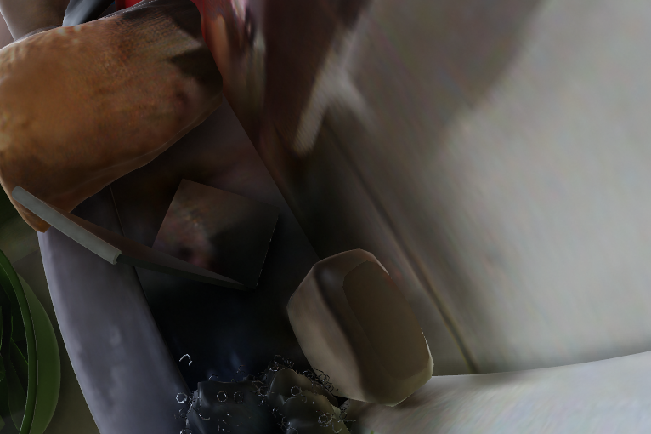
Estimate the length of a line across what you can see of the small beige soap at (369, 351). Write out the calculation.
Actual size: about 3.8 cm
Edge pixels: (316, 262), (400, 402)
Apparent size = sqrt((400 - 316)^2 + (402 - 262)^2) = 163 px
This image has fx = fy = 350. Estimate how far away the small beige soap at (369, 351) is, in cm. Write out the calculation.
Depth = focal length * actual size / apparent size = 350 * 3.8 / 163 = 8.2 cm
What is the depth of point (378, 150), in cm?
8.4
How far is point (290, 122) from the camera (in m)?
0.123
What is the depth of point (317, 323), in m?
0.088
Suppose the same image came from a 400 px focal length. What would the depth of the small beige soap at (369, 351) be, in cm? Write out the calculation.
Depth = focal length * actual size / apparent size = 400 * 3.8 / 163 = 9.3 cm
